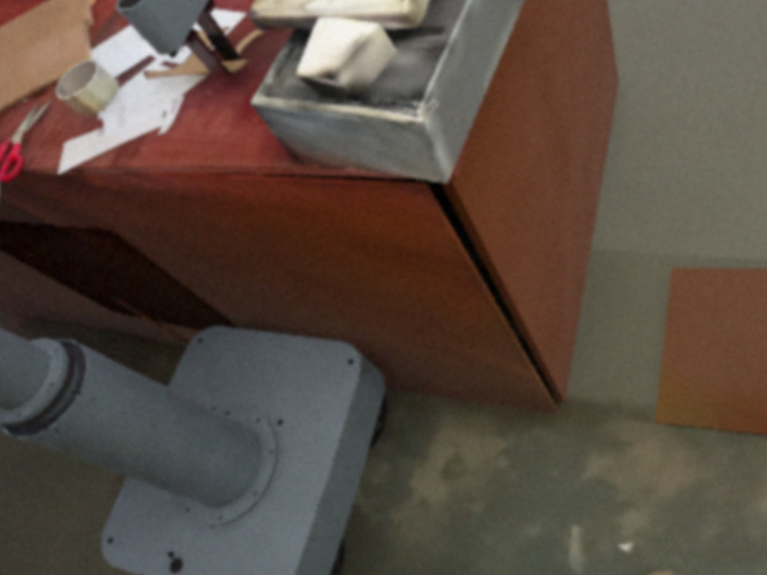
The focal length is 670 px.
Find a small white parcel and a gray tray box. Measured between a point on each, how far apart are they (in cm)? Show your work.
Small white parcel: pixel (330, 60), depth ≈ 75.0 cm
Gray tray box: pixel (397, 138), depth ≈ 80.9 cm
Gap across the image ≈ 10.5 cm
Depth gap = 80.9 - 75.0 = 5.9 cm
Straight-line distance = √(gap across the image² + depth gap²) = √(10.5² + 5.9²) = 12.0 cm
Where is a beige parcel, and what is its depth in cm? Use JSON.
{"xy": [302, 2], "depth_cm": 81.9}
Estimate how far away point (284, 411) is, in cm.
148.3
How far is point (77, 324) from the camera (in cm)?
232.3
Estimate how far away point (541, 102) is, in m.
1.320
